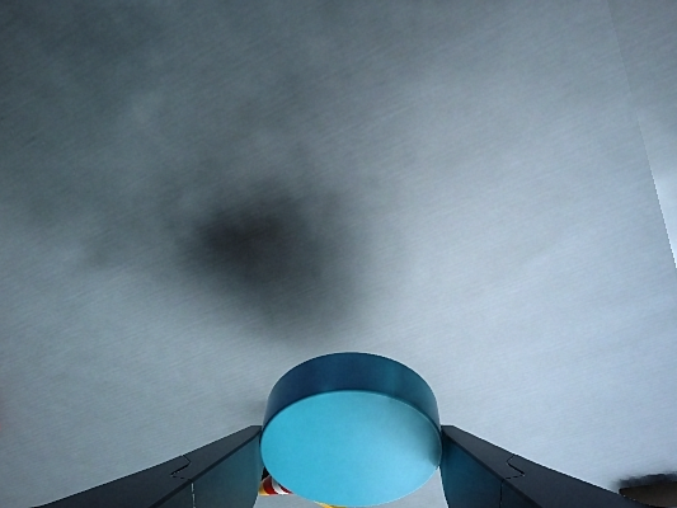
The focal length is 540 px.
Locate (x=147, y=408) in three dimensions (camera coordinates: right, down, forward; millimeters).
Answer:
(-74, 60, 213)

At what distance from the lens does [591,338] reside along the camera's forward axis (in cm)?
18.4

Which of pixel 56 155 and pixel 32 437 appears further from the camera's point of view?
pixel 32 437

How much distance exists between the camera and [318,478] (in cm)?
15.6

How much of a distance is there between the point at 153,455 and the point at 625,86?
21.9 cm

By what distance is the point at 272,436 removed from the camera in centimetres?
14.7

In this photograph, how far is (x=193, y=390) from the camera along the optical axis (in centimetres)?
20.6

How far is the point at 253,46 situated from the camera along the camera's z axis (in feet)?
0.450

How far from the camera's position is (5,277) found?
18.1 cm

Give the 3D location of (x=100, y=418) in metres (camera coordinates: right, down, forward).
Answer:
(-0.094, 0.065, 0.217)

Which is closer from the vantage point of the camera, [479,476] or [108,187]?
[479,476]

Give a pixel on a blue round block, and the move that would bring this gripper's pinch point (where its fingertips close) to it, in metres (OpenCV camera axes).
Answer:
[329,447], offset (-0.008, 0.000, -0.010)

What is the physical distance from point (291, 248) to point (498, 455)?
8.5 cm

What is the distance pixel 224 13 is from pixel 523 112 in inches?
3.20

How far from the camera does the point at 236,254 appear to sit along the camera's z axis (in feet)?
0.564

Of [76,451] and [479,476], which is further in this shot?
[76,451]

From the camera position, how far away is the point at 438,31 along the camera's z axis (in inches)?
5.23

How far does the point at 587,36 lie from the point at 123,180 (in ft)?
0.434
